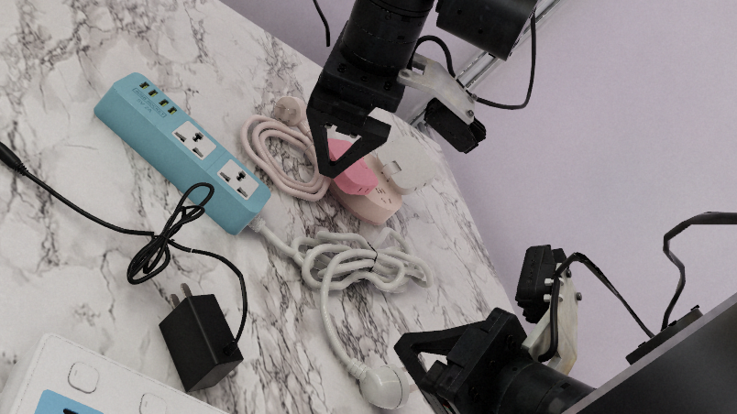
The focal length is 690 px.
Operator: How long would the black plug at <205, 343> be if I held it up to a ruler?
1: 125 mm 2: 267 mm 3: 58 mm 4: 27 mm
Robot: 3
Operator: To pick up the white flat plug adapter at <401, 166>, how wide is it across?
1: 58 mm 2: 108 mm 3: 201 mm
Robot: 1
Operator: Does the width of the black plug at <205, 343> exceed 20 mm?
1: Yes 2: No
Robot: 1
